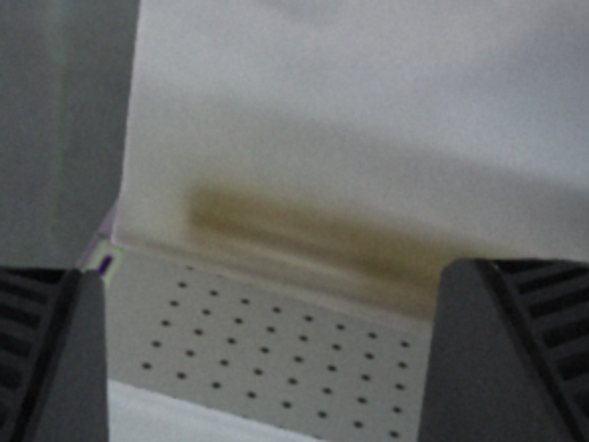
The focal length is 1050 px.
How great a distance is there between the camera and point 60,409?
0.059 meters

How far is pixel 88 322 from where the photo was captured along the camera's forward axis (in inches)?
2.69

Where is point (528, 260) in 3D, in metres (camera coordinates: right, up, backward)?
(0.015, -0.003, -0.070)

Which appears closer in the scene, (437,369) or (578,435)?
(578,435)

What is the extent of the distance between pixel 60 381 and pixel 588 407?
29 mm

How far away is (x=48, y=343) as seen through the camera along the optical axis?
0.200 ft

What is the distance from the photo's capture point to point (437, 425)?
7.6 cm

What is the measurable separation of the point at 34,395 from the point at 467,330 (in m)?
0.028

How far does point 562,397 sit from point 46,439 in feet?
0.090

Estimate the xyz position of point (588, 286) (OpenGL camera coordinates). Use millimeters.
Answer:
(18, -4, -66)

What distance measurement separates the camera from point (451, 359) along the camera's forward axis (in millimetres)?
73

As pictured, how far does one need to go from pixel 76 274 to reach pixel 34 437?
19 mm

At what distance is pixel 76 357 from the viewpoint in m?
0.064

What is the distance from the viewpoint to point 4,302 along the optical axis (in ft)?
0.206

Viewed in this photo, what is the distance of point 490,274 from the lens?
0.068m

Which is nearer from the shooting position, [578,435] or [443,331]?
[578,435]

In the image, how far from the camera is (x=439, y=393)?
2.99 inches

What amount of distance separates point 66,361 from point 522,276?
29 mm

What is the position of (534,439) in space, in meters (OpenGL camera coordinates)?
(0.013, -0.012, -0.056)
